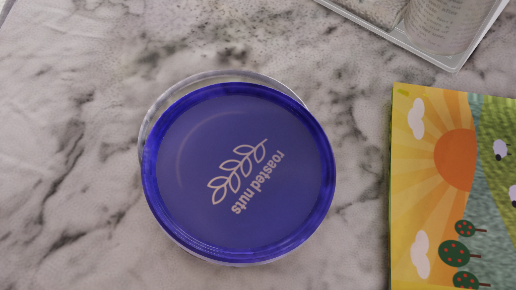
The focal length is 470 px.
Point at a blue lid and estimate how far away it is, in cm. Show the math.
Location: (262, 161)
Edge pixels: (150, 130), (324, 217)
Size in the image = √((324 − 150)² + (217 − 130)²) = 195 px
Physical size ≈ 8.6 cm
Depth = focal length × physical size / size in the image = 470 × 8.6 / 195 = 20.7 cm
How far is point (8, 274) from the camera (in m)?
0.251
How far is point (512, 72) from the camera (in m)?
0.332
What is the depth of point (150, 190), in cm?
20.0
